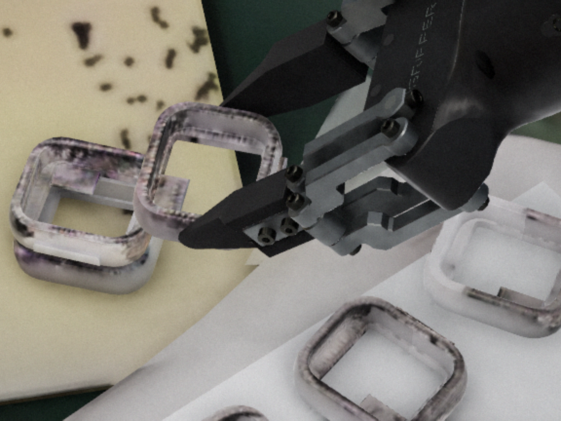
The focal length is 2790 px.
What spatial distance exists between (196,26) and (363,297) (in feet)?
0.56

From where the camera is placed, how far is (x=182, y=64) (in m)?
1.02

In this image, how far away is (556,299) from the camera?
90.1 centimetres

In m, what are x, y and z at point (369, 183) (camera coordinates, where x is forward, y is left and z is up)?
(0.842, -0.027, 0.008)

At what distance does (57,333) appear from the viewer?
95.1cm

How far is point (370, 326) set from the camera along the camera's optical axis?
908 mm

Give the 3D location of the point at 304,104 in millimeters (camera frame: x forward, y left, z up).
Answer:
(906, -8, 34)

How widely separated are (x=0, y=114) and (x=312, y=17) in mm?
123

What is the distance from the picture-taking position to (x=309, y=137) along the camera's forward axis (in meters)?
1.00

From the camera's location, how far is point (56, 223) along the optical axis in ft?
3.21

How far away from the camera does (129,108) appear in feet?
3.31

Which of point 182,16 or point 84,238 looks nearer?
point 84,238

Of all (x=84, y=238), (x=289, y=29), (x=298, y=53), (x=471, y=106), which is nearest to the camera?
(x=471, y=106)

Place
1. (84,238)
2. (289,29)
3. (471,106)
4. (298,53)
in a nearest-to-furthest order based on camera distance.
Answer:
1. (471,106)
2. (298,53)
3. (84,238)
4. (289,29)

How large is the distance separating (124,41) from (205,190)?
0.245ft

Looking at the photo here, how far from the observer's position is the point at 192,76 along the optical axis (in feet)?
3.34

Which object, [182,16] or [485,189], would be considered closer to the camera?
[485,189]

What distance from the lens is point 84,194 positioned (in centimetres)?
98.2

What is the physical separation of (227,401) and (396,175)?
0.12m

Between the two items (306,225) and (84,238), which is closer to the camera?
(306,225)

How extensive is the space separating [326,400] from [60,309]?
121 mm

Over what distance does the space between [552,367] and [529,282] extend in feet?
0.11

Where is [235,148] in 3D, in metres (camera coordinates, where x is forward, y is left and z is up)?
(0.918, 0.015, 0.020)
